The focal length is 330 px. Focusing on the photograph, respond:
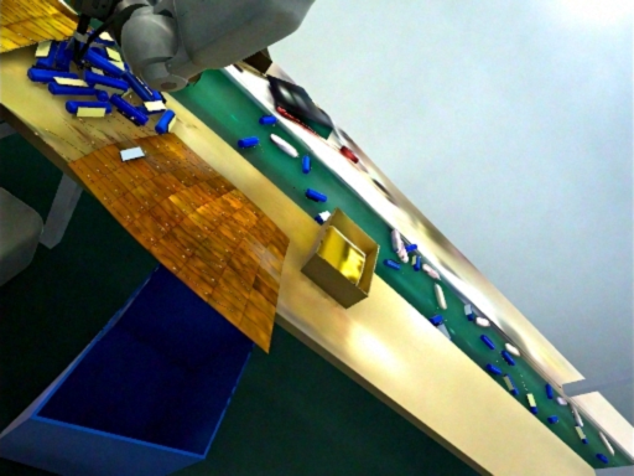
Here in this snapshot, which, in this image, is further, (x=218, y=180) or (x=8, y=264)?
(x=8, y=264)

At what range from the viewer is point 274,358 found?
1.468 metres

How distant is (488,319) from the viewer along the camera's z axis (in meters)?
1.343

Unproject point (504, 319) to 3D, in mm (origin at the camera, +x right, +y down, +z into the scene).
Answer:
(819, 354, 1459)

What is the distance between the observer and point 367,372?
0.702 metres

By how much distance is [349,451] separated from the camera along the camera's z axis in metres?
1.481

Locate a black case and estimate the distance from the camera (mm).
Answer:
(285,99), 1062 mm

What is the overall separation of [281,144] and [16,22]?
1.891ft

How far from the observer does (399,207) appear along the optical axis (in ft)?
4.295

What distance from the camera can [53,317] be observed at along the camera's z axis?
1.018m

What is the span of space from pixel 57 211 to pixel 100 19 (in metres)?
0.742

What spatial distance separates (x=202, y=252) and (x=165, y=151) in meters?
0.219

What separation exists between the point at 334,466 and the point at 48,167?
63.97 inches

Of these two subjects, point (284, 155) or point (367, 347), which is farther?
point (284, 155)

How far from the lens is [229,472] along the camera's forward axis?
112.0 centimetres

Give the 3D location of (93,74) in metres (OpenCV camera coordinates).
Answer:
(-0.380, -0.277, 0.568)

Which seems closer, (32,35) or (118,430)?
(32,35)

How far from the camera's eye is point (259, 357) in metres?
1.422
